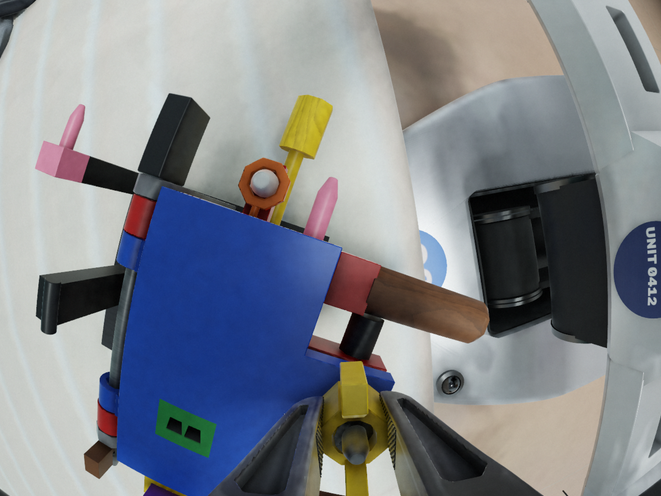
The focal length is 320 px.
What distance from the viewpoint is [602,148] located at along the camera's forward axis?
17.5 cm

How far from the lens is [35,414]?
21.2 centimetres

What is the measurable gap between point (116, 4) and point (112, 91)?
0.119 metres

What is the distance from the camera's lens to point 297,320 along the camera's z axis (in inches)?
3.83

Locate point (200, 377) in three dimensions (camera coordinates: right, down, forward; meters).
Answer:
(-0.046, 0.045, 0.097)

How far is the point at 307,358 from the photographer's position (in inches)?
3.85

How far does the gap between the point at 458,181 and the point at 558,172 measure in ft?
0.623

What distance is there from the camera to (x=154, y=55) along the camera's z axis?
0.680 ft

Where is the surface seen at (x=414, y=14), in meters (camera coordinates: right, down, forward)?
(0.213, -0.590, 0.624)

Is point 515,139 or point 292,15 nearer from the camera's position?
point 292,15

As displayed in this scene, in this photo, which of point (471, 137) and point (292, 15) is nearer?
point (292, 15)

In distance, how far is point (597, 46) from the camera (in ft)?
0.487

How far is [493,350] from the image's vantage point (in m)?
0.396

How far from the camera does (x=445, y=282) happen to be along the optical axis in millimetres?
395

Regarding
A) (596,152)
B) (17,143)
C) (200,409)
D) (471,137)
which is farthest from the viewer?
(471,137)

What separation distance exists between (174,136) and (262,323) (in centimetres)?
7.4

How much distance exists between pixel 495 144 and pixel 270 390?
44.0 cm
